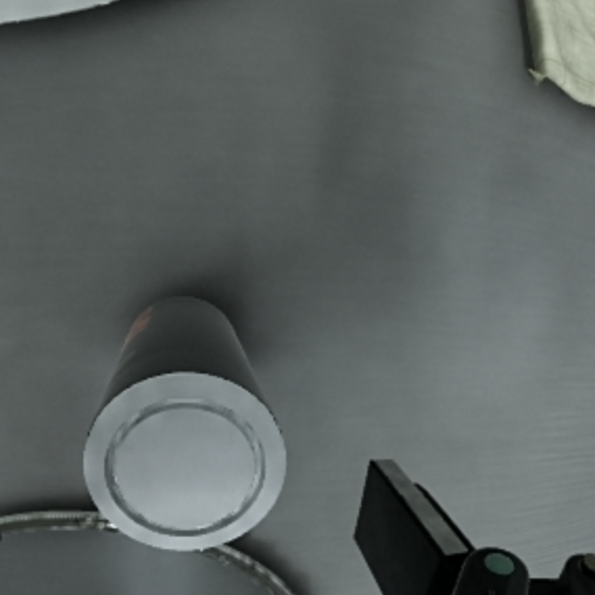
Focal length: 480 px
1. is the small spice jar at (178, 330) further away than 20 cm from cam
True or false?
false
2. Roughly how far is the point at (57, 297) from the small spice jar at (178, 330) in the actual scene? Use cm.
Close to 7.0 cm.
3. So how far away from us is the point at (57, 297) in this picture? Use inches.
About 6.1 in.
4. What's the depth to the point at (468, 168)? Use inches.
Around 7.3 in.
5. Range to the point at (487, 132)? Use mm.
About 186 mm from the camera.
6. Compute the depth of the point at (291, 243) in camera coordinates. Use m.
The depth is 0.174 m.
